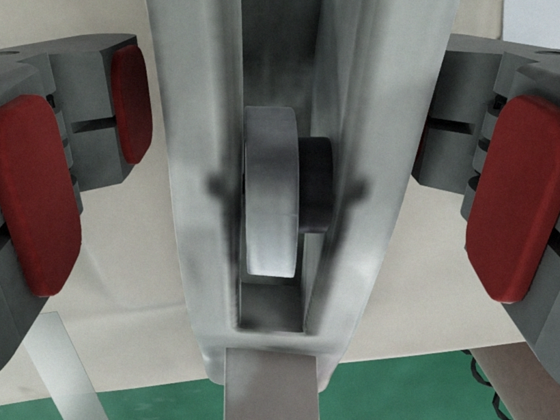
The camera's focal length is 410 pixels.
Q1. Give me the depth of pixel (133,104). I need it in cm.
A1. 11.3

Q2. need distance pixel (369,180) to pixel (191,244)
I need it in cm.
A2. 4.9

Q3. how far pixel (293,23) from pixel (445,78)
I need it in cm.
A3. 5.6

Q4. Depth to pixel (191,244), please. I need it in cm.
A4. 11.0

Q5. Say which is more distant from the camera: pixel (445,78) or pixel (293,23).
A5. pixel (293,23)

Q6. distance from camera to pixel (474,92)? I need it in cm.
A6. 9.9

